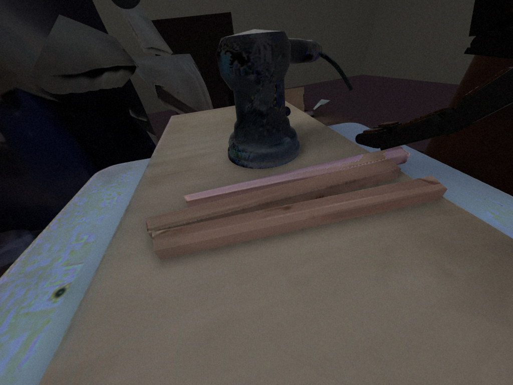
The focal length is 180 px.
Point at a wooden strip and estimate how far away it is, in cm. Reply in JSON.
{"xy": [202, 234], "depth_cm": 15.9}
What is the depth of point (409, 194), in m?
0.172
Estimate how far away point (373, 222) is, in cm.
16.8
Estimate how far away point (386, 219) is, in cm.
16.9
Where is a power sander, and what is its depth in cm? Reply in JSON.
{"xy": [258, 144], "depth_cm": 24.8}
